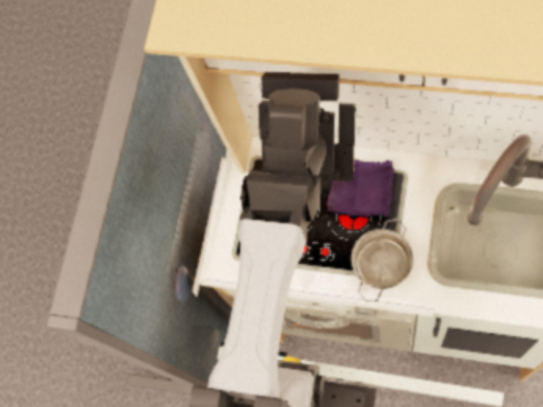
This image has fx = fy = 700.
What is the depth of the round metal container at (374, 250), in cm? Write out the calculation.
True size ≈ 10.1 cm
Opposite edges: (352, 267), (412, 252)
Apparent size = √((412 − 352)² + (267 − 252)²) = 62 px
Depth = focal length × true size / apparent size = 700 × 10.1 / 62 = 114.0 cm
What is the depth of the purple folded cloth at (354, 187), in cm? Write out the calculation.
True size ≈ 10.3 cm
Opposite edges: (331, 186), (392, 189)
Apparent size = √((392 − 331)² + (189 − 186)²) = 61 px
Depth = focal length × true size / apparent size = 700 × 10.3 / 61 = 118.2 cm
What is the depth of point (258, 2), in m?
0.823
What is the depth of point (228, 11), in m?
0.824
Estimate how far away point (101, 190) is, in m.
1.002
